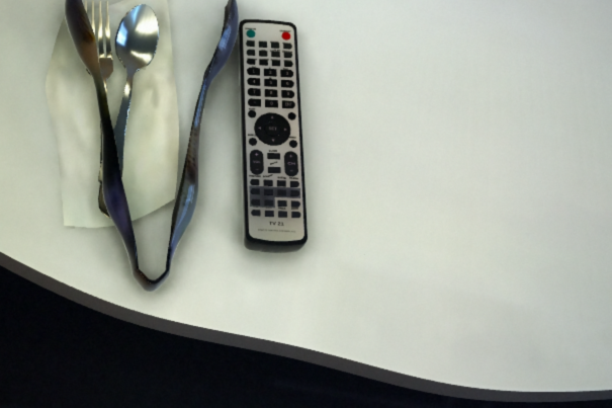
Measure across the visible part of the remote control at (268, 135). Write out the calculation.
Physical size ≈ 5.0 cm
Endpoints: (240, 136), (302, 135)
Size in pixels = √((302 − 240)² + (136 − 135)²) = 62 px
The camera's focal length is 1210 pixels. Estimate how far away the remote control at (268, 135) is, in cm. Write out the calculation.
Depth = focal length × physical size ÷ size in pixels = 1210 × 5.0 ÷ 62 = 97.6 cm
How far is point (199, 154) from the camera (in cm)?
98.0
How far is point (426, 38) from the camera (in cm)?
106.2
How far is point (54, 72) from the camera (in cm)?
99.2
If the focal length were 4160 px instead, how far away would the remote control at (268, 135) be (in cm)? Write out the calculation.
Depth = focal length × physical size ÷ size in pixels = 4160 × 5.0 ÷ 62 = 335.5 cm
